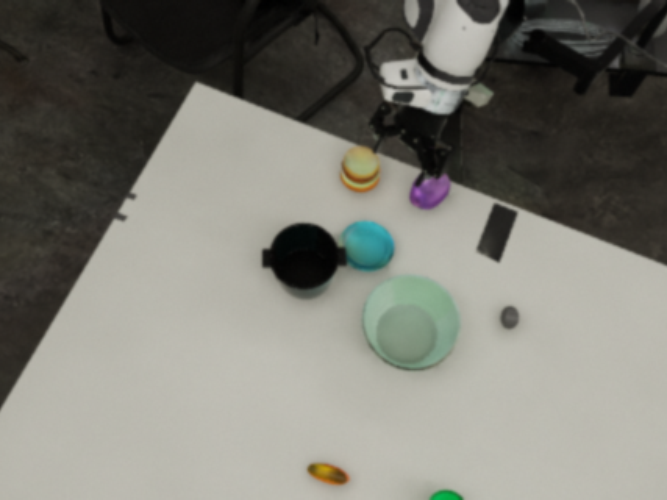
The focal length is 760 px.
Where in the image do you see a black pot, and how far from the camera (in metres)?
[310,261], 1.330 metres

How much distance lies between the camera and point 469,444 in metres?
1.229

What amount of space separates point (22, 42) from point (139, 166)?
23.18 inches

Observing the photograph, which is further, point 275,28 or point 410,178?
point 275,28

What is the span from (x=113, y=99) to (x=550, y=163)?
1.358 meters

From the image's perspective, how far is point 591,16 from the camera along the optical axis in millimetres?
1611

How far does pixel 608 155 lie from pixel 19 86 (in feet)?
5.999

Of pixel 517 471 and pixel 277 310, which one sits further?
pixel 277 310

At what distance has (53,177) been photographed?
2241 mm

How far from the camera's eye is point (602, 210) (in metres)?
2.272

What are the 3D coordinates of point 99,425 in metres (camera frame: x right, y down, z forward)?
(-0.374, 0.281, 1.218)

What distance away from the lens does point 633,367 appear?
128.6 centimetres

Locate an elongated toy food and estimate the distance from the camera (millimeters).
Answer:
[333, 472], 1185 millimeters

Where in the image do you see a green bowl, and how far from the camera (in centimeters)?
(414, 324), 129.7 centimeters

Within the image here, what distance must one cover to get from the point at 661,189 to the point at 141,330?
170.5cm

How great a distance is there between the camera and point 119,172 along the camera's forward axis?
2.255 m

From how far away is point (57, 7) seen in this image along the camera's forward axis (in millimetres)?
2463

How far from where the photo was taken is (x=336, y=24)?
245.0 centimetres

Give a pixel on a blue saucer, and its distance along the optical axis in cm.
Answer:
(370, 249), 134.3 cm

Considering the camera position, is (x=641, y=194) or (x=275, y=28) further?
(x=641, y=194)

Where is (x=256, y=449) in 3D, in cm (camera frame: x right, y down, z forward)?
(-12.2, 31.8, 121.4)
